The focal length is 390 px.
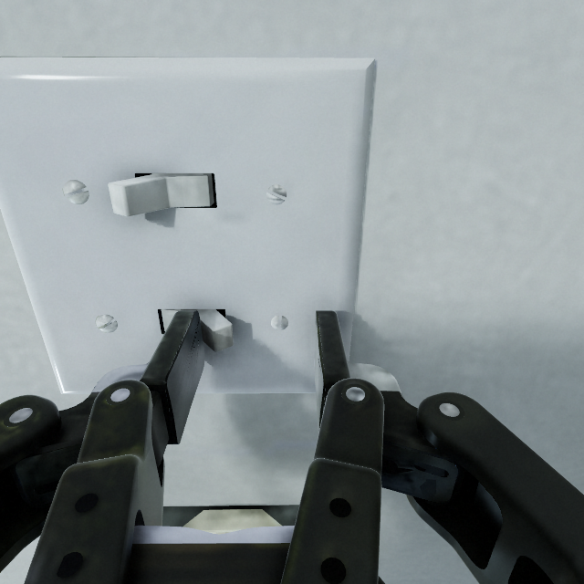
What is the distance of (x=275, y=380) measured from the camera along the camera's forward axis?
148mm

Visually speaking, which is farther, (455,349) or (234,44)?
(455,349)

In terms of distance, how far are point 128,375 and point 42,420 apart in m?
0.02

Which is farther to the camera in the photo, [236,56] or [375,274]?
[375,274]

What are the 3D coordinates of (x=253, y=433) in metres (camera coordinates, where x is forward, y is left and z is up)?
(0.167, 0.017, -0.061)

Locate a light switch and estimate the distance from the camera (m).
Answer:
(151, 187), 0.109 m

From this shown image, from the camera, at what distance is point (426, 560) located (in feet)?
0.69

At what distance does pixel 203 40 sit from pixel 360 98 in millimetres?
45

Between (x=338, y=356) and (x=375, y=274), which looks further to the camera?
(x=375, y=274)

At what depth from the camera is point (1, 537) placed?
0.263ft

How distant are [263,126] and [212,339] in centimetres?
6.6

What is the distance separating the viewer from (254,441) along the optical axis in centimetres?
16.9

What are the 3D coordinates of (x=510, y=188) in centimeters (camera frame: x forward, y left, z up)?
(12.2, -6.9, 3.3)

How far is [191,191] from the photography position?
116 mm

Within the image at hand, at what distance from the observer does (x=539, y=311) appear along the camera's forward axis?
0.467 feet

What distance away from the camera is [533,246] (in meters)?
0.13

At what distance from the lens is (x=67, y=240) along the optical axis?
0.12 meters

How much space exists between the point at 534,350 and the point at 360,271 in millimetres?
78
